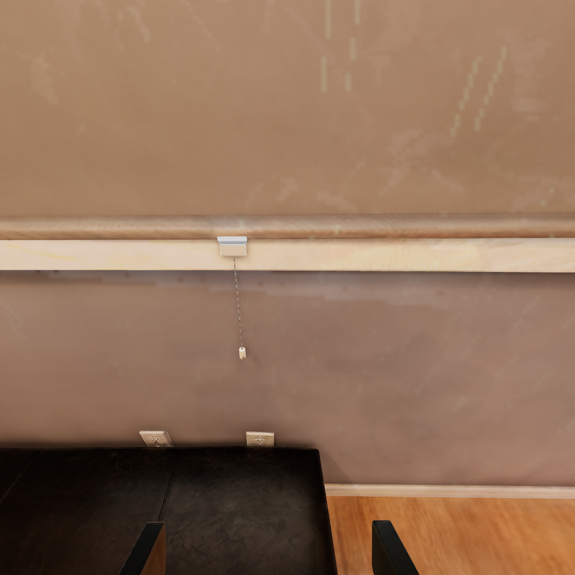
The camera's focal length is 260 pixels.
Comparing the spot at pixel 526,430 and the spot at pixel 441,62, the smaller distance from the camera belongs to the spot at pixel 441,62.
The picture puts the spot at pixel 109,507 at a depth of 55.0 centimeters.
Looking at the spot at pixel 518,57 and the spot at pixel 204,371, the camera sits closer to the spot at pixel 518,57.
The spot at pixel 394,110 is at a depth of 31.3 centimeters.
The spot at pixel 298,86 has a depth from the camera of 29.5 centimeters.
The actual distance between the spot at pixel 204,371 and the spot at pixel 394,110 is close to 55.7 centimeters.
